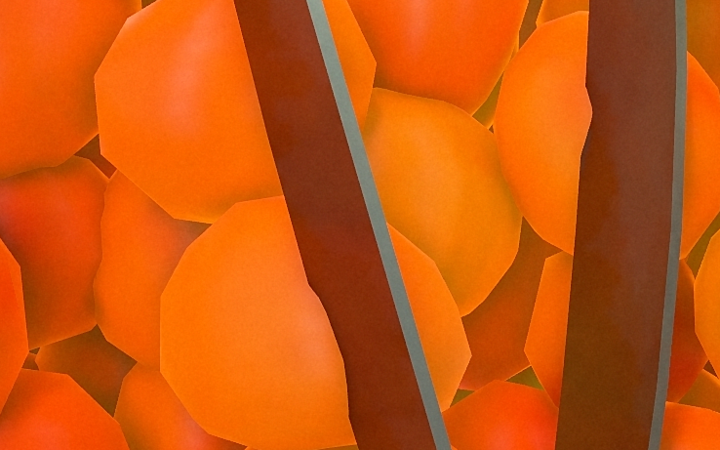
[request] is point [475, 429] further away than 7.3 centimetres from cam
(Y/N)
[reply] Y
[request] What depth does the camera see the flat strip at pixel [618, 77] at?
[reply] roughly 13.8 centimetres
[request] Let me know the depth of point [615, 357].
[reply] roughly 13.3 centimetres
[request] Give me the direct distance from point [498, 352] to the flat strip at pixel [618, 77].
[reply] roughly 4.6 centimetres
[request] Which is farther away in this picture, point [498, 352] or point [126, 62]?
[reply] point [498, 352]
